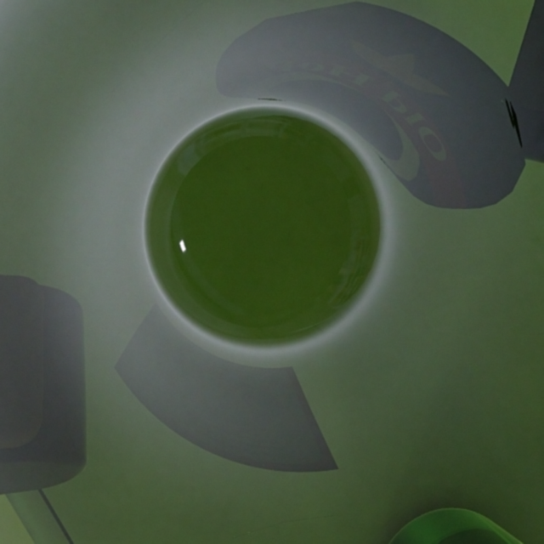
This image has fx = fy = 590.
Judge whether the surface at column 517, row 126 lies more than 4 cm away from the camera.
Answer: Yes
